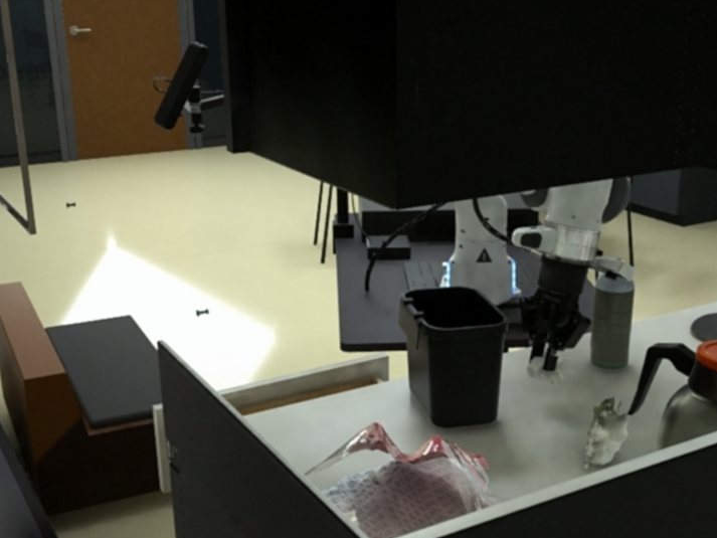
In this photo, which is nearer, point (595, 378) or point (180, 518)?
point (180, 518)

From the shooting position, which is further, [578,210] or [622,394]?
[622,394]

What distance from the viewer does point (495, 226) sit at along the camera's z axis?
211.4 centimetres

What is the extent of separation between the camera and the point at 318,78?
888 mm

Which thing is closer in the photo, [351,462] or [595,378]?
[351,462]

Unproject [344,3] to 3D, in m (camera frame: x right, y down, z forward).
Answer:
(-0.011, -0.218, 0.825)

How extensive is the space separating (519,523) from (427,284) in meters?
1.383

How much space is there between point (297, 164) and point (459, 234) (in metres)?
1.225

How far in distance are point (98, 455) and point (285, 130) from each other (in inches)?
81.63

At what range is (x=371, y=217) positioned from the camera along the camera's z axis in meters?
2.692

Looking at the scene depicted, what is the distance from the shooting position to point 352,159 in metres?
0.854

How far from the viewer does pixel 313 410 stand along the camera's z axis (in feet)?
5.046

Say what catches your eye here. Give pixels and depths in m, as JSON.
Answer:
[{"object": "spray can", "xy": [613, 329], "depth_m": 1.645}, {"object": "black trash bin", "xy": [452, 389], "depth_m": 1.442}, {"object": "plastic bag", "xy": [475, 494], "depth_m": 1.091}, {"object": "white tissue", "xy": [603, 438], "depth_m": 1.341}]

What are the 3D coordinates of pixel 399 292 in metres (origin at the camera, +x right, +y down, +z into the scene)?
(0.097, 0.054, 2.318)

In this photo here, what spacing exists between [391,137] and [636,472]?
482 mm

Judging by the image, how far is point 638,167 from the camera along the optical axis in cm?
91.8

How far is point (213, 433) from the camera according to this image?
4.128ft

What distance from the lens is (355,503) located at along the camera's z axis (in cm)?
123.1
